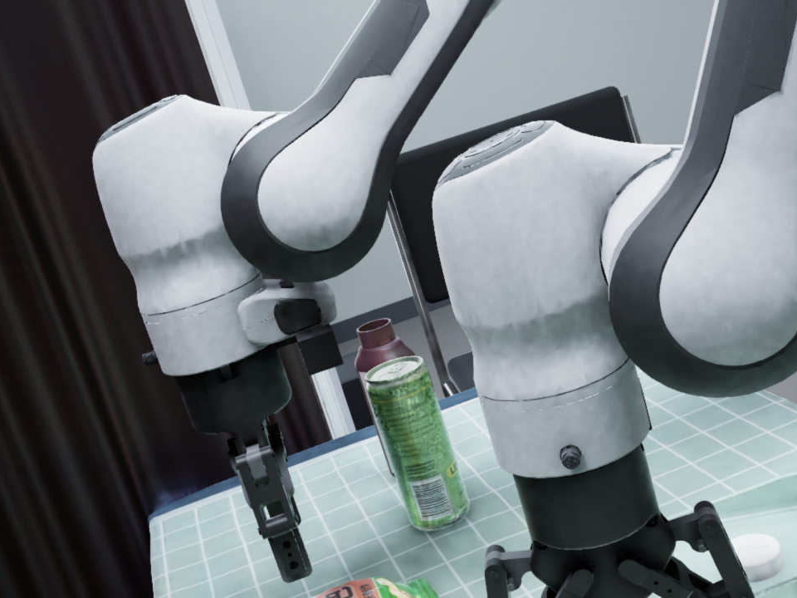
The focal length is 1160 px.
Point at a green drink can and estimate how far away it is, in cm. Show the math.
Position in the image: (408, 388)
Opposite edges: (391, 360), (445, 527)
Apparent span = sqrt((445 - 391)**2 + (527 - 360)**2) = 176 px
True span ~ 15.5 cm
Distance = focal length * true span / apparent span = 1160 * 15.5 / 176 = 102.2 cm
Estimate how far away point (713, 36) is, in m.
0.499
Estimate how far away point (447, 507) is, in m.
1.020
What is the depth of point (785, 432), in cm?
100.6
